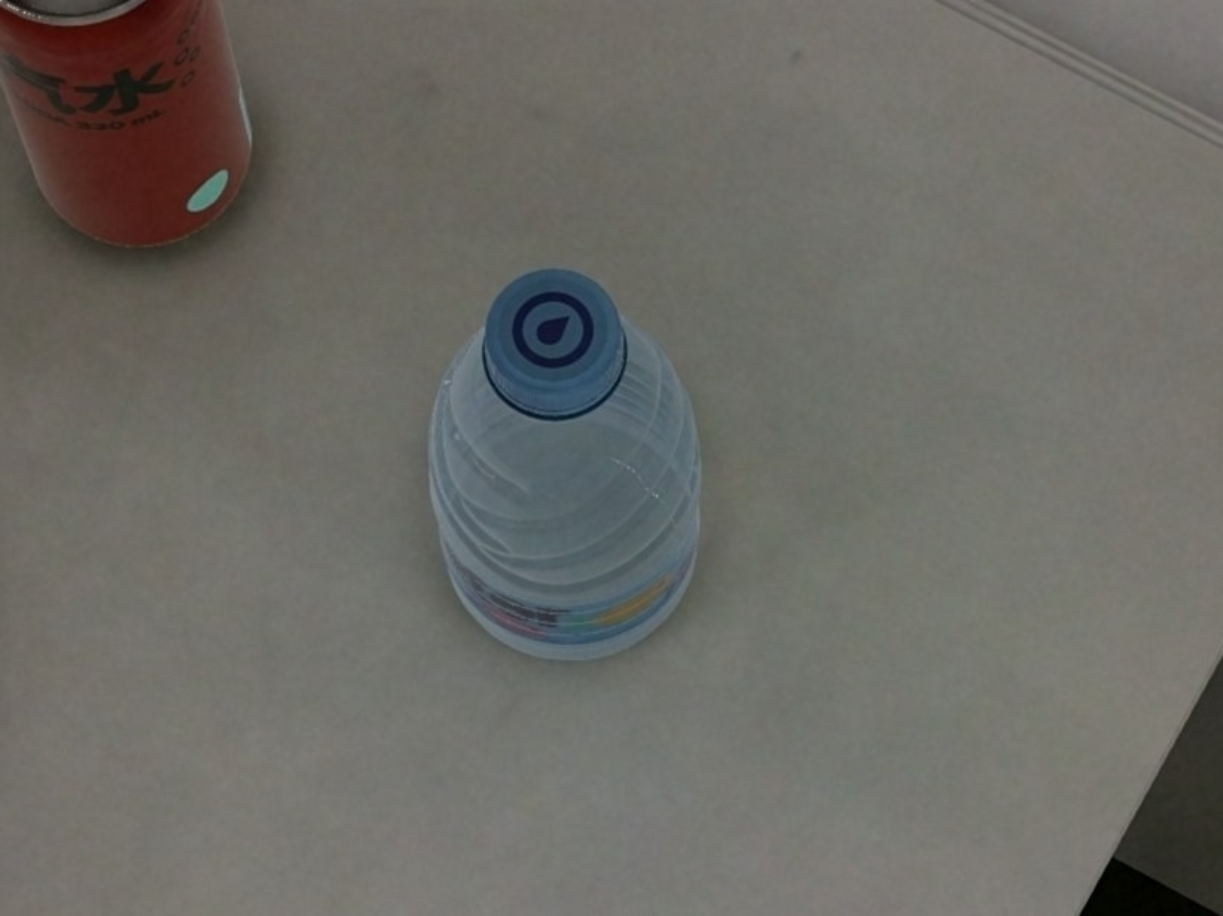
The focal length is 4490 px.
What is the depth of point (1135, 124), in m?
1.193
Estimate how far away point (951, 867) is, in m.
1.132
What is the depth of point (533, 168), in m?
1.187
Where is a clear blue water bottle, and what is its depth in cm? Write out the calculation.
Location: (616, 531)
Edges: (431, 502), (700, 478)
Apparent size = sqrt((700 - 431)^2 + (502 - 478)^2) = 270 px
True size ≈ 6.5 cm
Distance from the camera = focal length * true size / apparent size = 4490 * 6.5 / 270 = 108.1 cm
